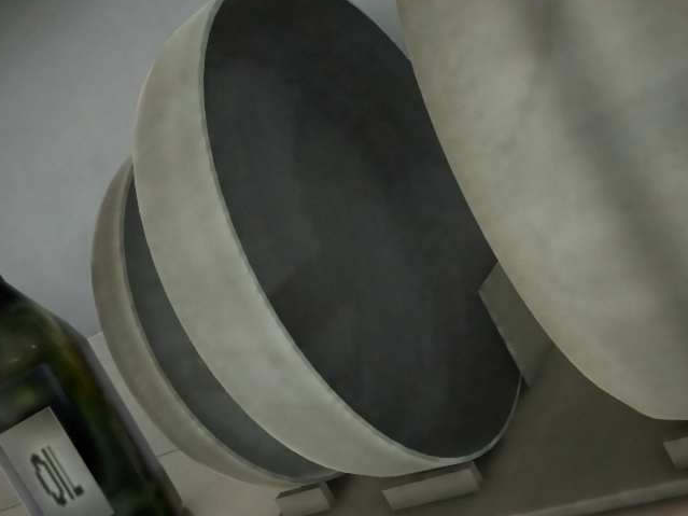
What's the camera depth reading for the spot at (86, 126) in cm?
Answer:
roughly 76.5 cm
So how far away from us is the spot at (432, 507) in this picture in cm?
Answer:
roughly 41.0 cm
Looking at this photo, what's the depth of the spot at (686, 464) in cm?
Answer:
roughly 32.5 cm
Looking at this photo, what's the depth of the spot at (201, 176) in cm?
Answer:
roughly 32.4 cm
